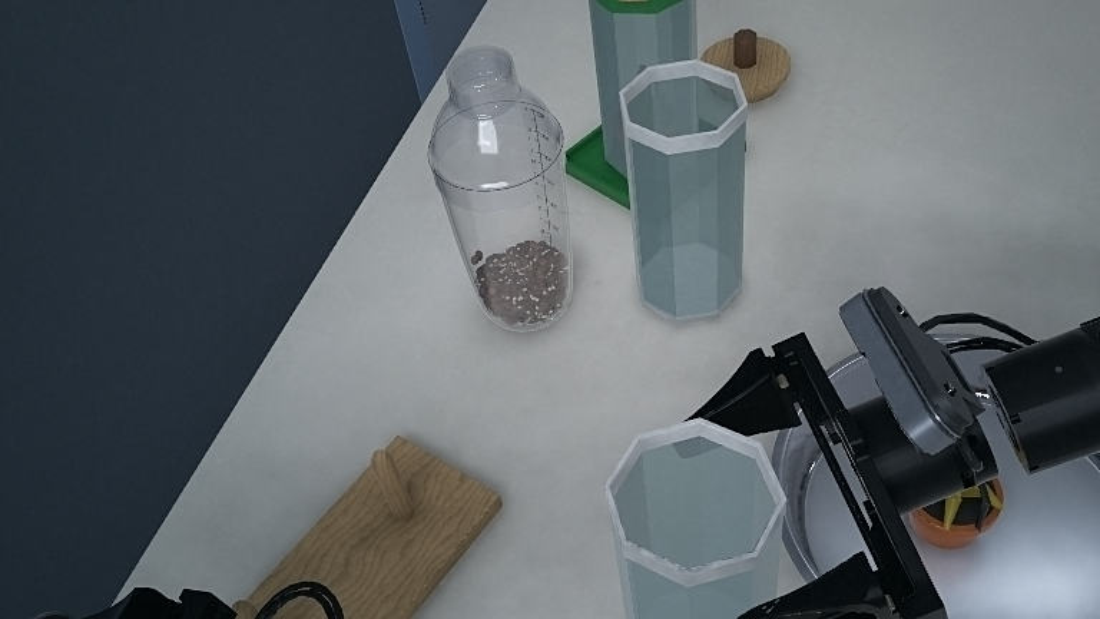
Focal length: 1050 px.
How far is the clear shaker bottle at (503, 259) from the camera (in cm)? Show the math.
True span ≈ 7.8 cm
Edges: (465, 267), (571, 246)
Span in pixels = sqrt((571 - 465)^2 + (267 - 246)^2) = 108 px
Distance = focal length * true span / span in pixels = 1050 * 7.8 / 108 = 75.8 cm
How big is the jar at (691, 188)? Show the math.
True span ≈ 19.3 cm
Edges: (679, 61), (704, 320)
Span in pixels = sqrt((704 - 679)^2 + (320 - 61)^2) = 260 px
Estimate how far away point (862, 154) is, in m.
0.890
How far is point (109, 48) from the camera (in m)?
1.103
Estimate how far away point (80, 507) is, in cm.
123.5
